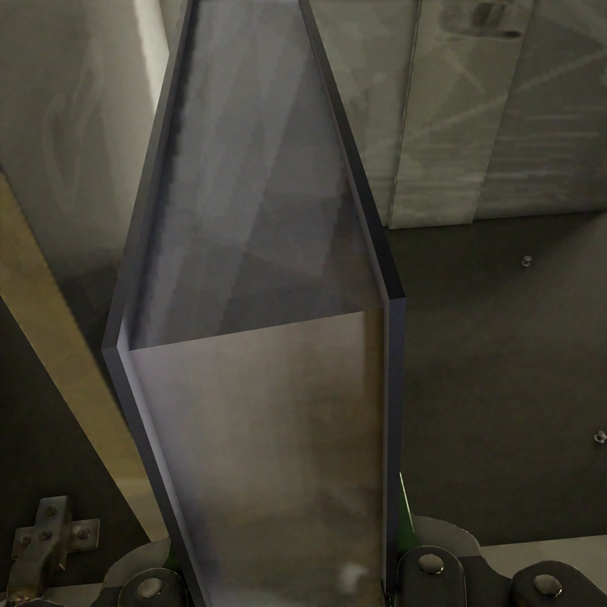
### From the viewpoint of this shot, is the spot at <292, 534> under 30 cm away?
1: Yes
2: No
1

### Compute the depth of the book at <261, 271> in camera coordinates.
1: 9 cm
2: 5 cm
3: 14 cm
1

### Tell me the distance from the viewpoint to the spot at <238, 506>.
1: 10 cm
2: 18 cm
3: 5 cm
1

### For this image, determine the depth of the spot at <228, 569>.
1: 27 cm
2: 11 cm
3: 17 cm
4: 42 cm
2

